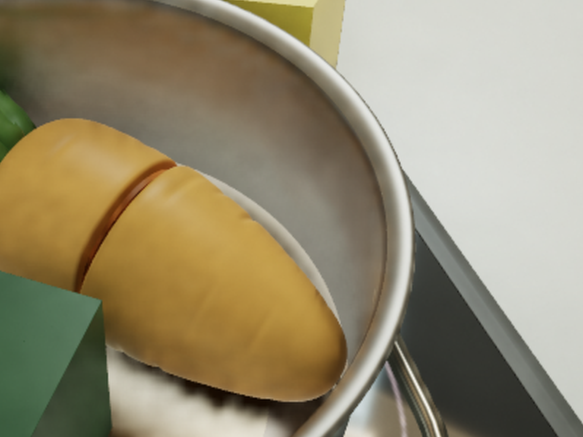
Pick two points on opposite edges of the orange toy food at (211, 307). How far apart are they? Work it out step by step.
Real size ≈ 4.7 cm
Edges: (114, 226), (318, 396)
Apparent size = √((318 − 114)² + (396 − 226)²) = 266 px
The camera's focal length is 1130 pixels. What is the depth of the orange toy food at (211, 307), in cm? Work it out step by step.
Depth = focal length × real size / apparent size = 1130 × 4.7 / 266 = 20.0 cm
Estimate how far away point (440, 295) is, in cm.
23.8
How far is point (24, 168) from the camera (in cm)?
20.3
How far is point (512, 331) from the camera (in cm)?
23.3
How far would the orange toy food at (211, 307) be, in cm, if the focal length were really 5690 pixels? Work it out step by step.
Depth = focal length × real size / apparent size = 5690 × 4.7 / 266 = 100.5 cm
